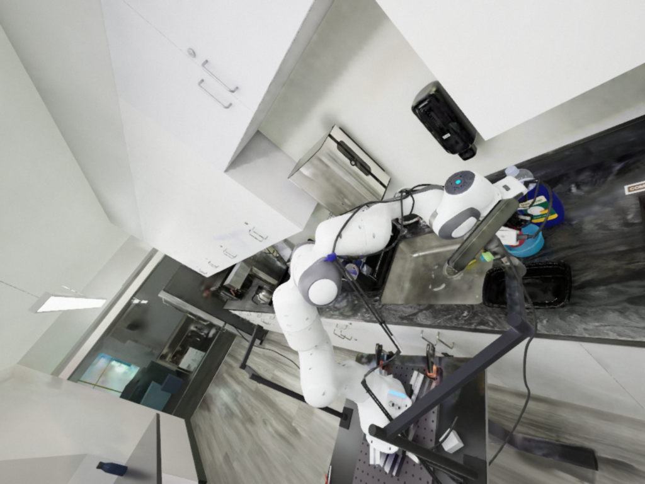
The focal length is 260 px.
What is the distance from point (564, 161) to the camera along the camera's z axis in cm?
90.8

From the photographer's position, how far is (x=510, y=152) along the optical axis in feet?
3.208

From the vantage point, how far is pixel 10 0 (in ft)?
2.955

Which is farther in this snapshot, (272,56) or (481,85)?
(272,56)

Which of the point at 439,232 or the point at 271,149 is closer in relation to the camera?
the point at 439,232

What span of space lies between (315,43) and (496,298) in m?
1.073

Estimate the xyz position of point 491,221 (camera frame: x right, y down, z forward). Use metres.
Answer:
(0.330, -0.040, 0.516)

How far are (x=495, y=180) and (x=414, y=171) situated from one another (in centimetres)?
32.6

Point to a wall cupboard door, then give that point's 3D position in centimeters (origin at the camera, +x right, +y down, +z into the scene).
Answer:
(201,120), at (-46.1, -46.3, 101.1)

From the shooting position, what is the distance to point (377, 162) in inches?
50.03

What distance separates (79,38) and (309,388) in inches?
54.21

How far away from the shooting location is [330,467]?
1042mm

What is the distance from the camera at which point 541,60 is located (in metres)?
0.481

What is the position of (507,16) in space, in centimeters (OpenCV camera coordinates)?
(31.6, -38.5, 45.2)

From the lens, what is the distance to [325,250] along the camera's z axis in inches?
24.67

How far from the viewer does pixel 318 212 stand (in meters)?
1.849

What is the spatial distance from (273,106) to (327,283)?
1008mm

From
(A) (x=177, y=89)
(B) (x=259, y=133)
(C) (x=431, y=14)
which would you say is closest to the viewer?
(C) (x=431, y=14)
